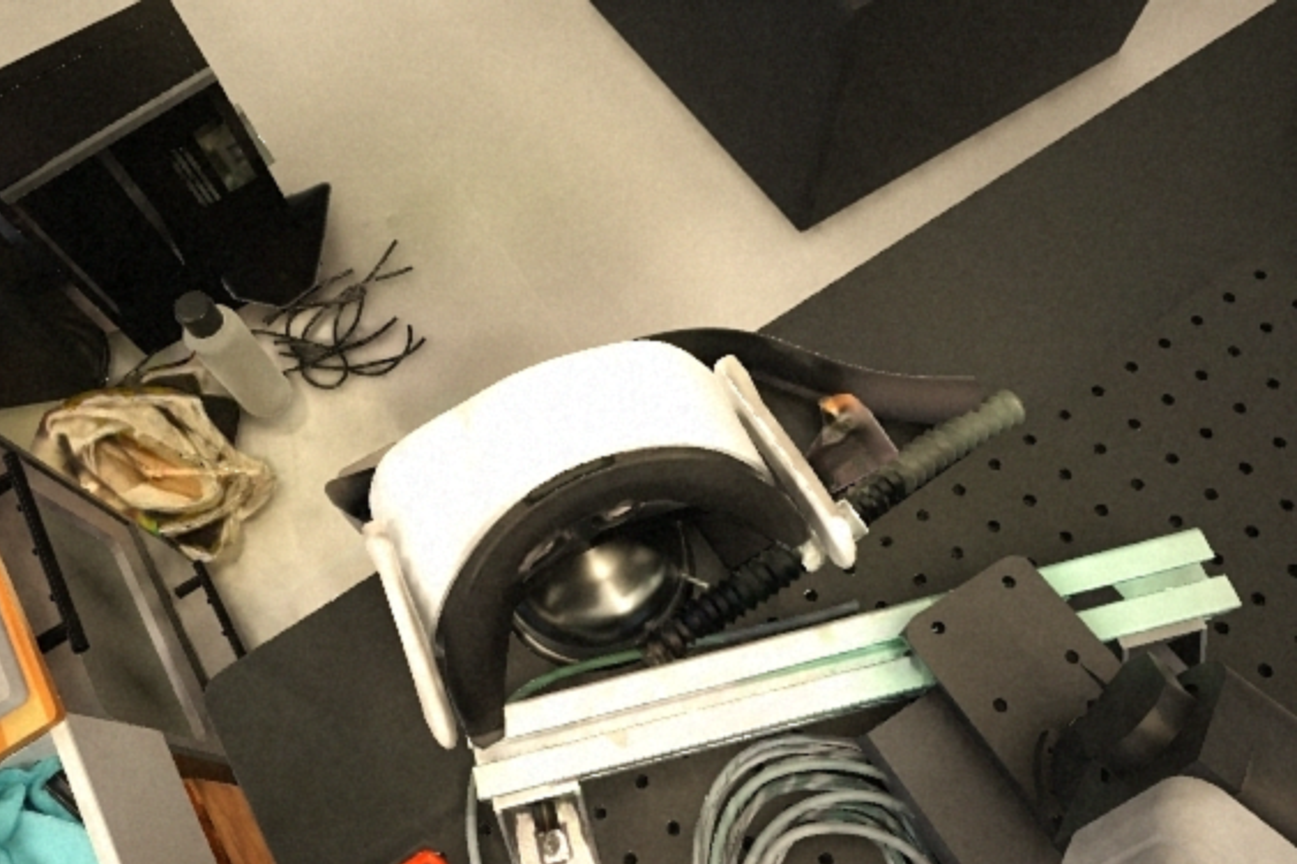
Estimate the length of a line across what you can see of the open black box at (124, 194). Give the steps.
True span ≈ 32.6 cm
Opposite edges: (48, 262), (229, 103)
Span in the image = √((229 − 48)² + (262 − 103)²) = 241 px
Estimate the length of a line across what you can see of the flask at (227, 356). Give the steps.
True span ≈ 7.5 cm
Opposite edges: (211, 371), (252, 334)
Span in the image = √((252 − 211)² + (371 − 334)²) = 55 px
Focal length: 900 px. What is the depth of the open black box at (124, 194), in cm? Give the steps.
Distance = focal length × true span ÷ span in the image = 900 × 32.6 ÷ 241 = 121.7 cm
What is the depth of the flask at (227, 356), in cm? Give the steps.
Distance = focal length × true span ÷ span in the image = 900 × 7.5 ÷ 55 = 122.7 cm
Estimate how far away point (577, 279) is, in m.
1.421
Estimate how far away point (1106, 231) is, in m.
0.555
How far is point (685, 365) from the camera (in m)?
0.390
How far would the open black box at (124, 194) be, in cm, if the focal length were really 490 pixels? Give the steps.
Distance = focal length × true span ÷ span in the image = 490 × 32.6 ÷ 241 = 66.3 cm
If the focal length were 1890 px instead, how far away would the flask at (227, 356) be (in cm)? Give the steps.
Distance = focal length × true span ÷ span in the image = 1890 × 7.5 ÷ 55 = 257.7 cm
